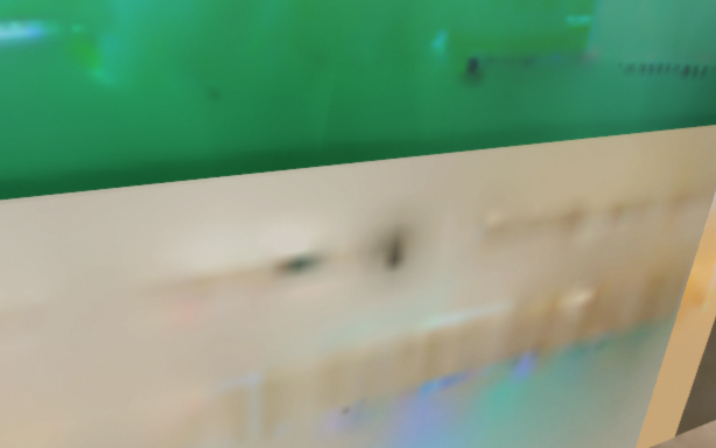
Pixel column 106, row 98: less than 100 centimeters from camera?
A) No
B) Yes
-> B
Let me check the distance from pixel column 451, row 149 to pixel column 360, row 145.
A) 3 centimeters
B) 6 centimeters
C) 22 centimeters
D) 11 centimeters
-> D
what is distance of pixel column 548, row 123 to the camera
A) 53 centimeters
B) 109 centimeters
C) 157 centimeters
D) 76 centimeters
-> D
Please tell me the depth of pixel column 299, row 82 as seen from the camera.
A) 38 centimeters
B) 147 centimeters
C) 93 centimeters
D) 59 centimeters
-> D
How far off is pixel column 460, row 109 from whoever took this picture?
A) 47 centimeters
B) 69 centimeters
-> B
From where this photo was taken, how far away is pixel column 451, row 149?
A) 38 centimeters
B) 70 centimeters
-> B
